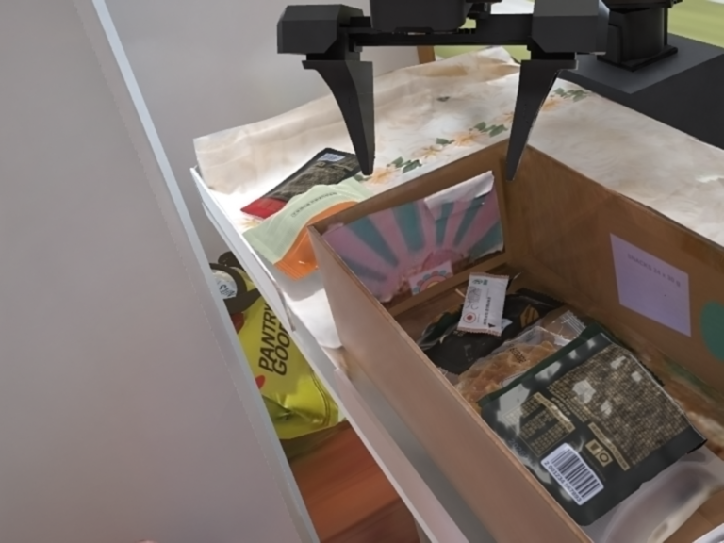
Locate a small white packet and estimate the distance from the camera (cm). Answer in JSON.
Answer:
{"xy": [475, 313], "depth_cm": 49.3}

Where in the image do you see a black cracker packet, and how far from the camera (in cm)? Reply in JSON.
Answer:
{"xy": [516, 308], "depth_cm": 50.6}

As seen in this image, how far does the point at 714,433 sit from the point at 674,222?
122 millimetres

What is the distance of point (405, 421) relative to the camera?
490 millimetres

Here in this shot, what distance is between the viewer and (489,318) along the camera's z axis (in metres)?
0.49

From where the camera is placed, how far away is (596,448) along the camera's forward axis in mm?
398

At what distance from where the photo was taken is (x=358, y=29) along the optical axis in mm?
449

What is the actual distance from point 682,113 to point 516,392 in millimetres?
567

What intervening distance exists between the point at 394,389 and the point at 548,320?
13.5cm

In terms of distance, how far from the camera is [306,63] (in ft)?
1.48

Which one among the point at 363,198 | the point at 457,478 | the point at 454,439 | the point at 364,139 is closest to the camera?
the point at 454,439

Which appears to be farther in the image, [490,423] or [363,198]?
[363,198]

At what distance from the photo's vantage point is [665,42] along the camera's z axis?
2.861 feet

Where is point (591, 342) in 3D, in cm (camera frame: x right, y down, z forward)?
(13.2, 4.1, 44.5)

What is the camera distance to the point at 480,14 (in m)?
0.43

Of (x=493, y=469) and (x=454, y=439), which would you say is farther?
(x=454, y=439)

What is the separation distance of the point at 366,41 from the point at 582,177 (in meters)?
0.16

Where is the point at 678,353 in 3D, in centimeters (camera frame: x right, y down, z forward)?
(19.7, 5.1, 48.1)

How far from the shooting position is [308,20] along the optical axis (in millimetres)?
442
